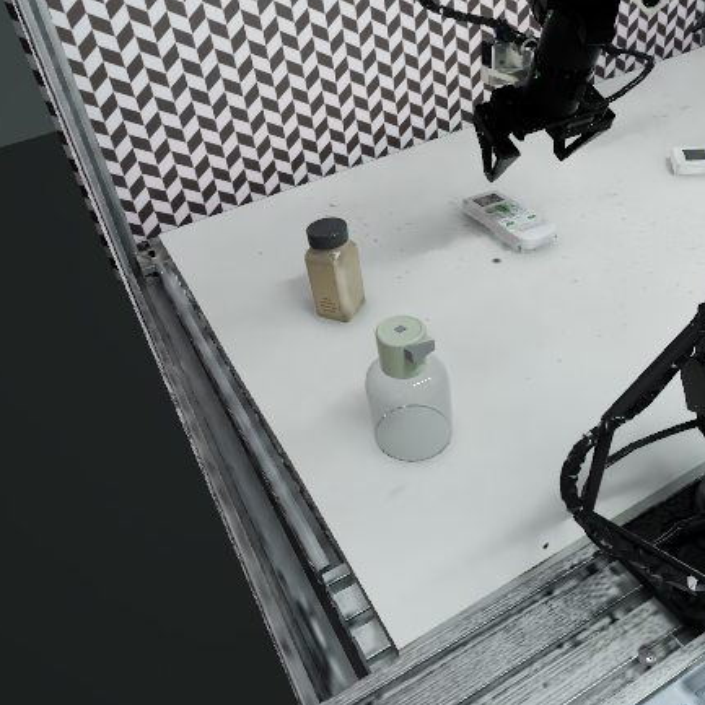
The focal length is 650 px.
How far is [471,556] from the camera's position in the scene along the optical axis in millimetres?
463

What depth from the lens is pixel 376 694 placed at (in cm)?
40.9

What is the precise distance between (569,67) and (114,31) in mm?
581

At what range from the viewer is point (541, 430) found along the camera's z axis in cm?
54.2

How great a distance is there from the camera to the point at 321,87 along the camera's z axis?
969 millimetres

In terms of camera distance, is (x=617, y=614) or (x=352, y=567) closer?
(x=617, y=614)

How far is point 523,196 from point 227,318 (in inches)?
16.93

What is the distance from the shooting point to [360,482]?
525 mm

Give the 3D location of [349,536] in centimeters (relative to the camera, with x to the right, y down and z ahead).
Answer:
(-0.3, 13.4, 48.8)

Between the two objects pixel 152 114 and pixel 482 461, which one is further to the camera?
pixel 152 114

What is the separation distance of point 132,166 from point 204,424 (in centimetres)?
43.6

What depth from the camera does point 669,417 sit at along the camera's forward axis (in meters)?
0.534

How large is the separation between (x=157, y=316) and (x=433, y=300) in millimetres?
390

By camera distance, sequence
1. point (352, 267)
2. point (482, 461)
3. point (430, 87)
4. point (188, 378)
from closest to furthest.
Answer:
point (482, 461) < point (352, 267) < point (188, 378) < point (430, 87)

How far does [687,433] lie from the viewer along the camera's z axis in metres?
0.519

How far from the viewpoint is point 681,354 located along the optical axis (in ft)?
1.185

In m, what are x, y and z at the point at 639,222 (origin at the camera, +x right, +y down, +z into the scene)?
(0.339, -0.156, 0.770)
